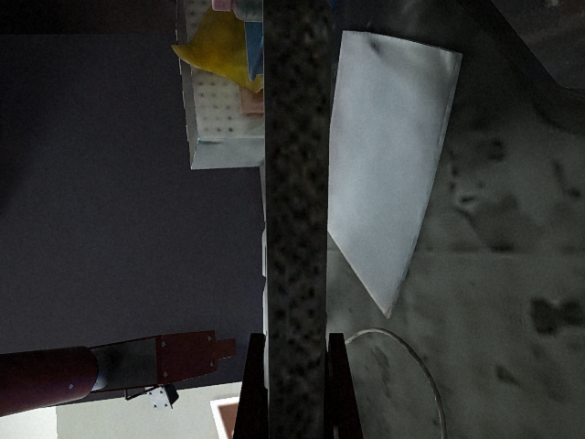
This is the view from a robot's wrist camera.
- From where the camera stands, is the spot at pixel [159, 367] or the cable at [392, 335] closer? Answer in a sentence.
- Of the two, the spot at pixel [159, 367] and the cable at [392, 335], the one nearest the camera is the cable at [392, 335].
- Of the spot at pixel [554, 74] and the white paper sheet at [378, 134], is the latter farther from the camera? Write 1 for yes and 0 for no.
- 1
- Which one is farther, camera-wise: the spot at pixel [552, 86] or the spot at pixel [301, 310]? Answer in a sentence.
- In terms of distance to the camera, between the spot at pixel [552, 86] and the spot at pixel [301, 310] the larger belongs to the spot at pixel [552, 86].
- How far from the camera would you say the spot at pixel [411, 56] is? Answer in inches. Answer in a sentence.
- The spot at pixel [411, 56] lies at roughly 9.6 inches from the camera.
- Taking depth into account, what's the distance between the cable at [392, 335] and the spot at pixel [264, 72]? Answer in inches. Reply in plain English.
- Straight-line distance, the cable at [392, 335] to the spot at pixel [264, 72]: 10.2 inches.
- Depth to the spot at pixel [286, 76], please. Answer in inches. Answer in a sentence.
- Looking through the camera, the spot at pixel [286, 76] is about 3.2 inches away.
- Now find how far the white paper sheet at [378, 134] is from the spot at pixel [301, 310]. Answer in inches. Answer in a sentence.
- Going straight from the spot at pixel [301, 310] to the white paper sheet at [378, 134] covers 9.1 inches.
